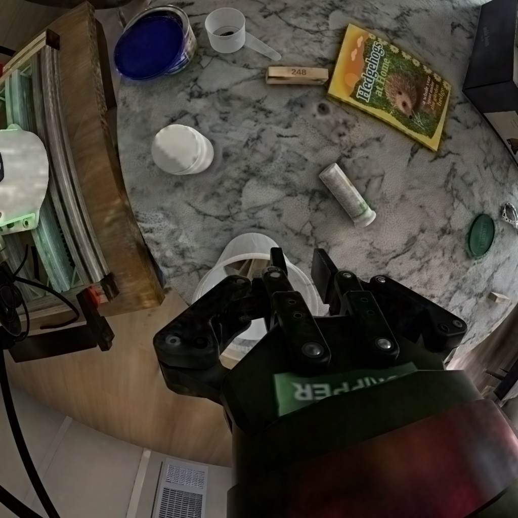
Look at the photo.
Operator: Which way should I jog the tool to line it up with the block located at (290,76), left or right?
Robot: right
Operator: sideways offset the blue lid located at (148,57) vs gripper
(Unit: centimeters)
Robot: 14.2 centimeters left
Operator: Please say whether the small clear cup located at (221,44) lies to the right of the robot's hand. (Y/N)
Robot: N
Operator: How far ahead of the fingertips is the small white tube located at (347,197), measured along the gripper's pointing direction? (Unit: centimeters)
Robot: 14.5 centimeters
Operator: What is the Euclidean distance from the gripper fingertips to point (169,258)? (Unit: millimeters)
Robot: 233 millimeters
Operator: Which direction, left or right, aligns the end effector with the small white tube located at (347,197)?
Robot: right
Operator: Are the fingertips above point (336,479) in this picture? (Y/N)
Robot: Y
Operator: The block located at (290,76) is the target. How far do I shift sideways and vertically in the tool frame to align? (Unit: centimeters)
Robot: 1.9 centimeters right and 16.7 centimeters up
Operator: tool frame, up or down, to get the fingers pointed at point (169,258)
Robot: down
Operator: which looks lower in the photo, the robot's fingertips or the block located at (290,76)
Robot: the robot's fingertips
